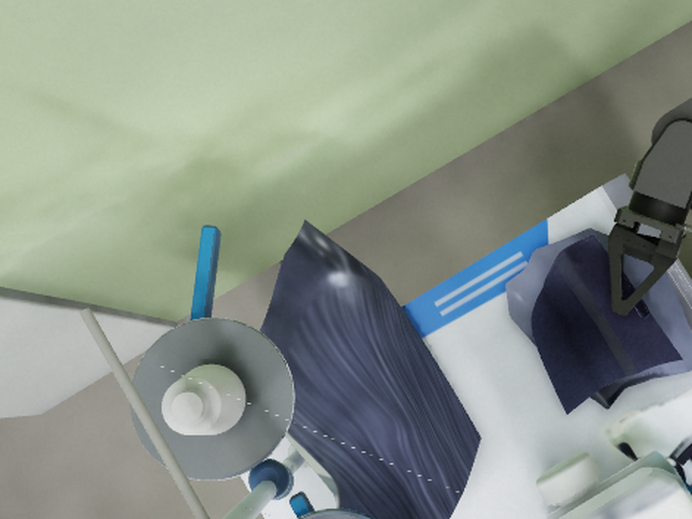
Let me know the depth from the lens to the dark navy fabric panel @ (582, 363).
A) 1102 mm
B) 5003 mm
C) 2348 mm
A)
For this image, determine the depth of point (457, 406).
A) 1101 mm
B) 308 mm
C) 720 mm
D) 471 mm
A)
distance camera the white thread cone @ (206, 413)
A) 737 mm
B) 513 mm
A)
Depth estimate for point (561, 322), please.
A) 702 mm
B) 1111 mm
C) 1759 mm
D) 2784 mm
B)
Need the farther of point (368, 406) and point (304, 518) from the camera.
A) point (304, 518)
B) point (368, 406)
B)
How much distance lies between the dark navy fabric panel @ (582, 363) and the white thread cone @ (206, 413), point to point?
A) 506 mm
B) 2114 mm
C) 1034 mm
A)
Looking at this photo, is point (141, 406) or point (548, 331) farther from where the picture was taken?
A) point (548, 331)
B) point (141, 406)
A)
